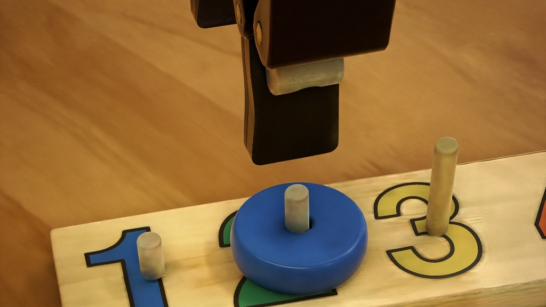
> The spot at <25, 150> vs the blue ring at <322, 250>, which is nearer the lens?
the blue ring at <322, 250>
> The spot at <79, 299> vs the spot at <64, 62>, which is nearer the lens?
the spot at <79, 299>
> Estimate, in the real 3D scene, the distance from the spot at <240, 186> to the blue ring at <322, 250>.
around 0.063 meters
> distance from camera to the spot at <240, 186>?
around 0.475 meters
> Say the depth of the spot at <14, 209>.
around 0.468 meters
> Which one is less deep in the scene, the spot at <466, 113> or the spot at <304, 252>?
the spot at <304, 252>
> Estimate how far the spot at <466, 113> lies from the spot at <25, 150> in the physical scene.
around 0.142 meters
> In three-dimensional space, how far apart are the spot at <64, 62> and the spot at <304, 252>?
around 0.148 meters
